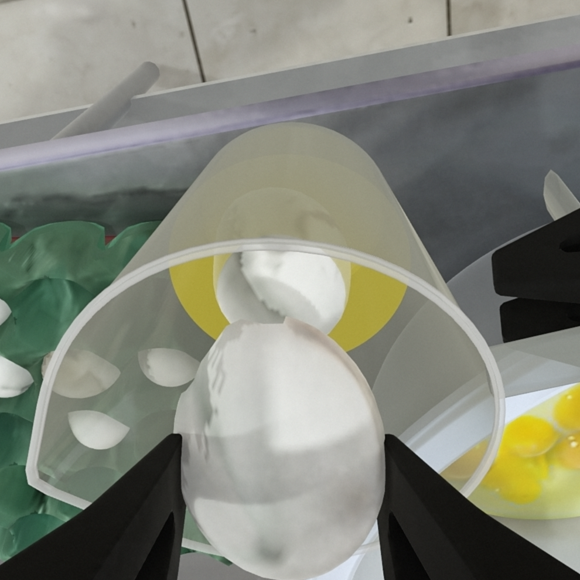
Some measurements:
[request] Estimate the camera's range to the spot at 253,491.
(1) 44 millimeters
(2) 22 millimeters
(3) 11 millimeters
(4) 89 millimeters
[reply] (4)
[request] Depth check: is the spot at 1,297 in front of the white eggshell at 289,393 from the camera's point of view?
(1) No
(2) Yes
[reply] (1)
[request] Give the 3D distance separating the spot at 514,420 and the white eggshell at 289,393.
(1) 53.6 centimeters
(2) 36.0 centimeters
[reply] (2)
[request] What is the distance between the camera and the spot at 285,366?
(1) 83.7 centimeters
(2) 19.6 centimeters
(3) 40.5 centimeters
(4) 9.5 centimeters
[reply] (4)
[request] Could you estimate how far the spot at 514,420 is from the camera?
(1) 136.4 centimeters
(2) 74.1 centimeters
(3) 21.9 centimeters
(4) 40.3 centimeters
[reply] (4)
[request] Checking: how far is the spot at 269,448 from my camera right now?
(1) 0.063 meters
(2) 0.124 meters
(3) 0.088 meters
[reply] (3)
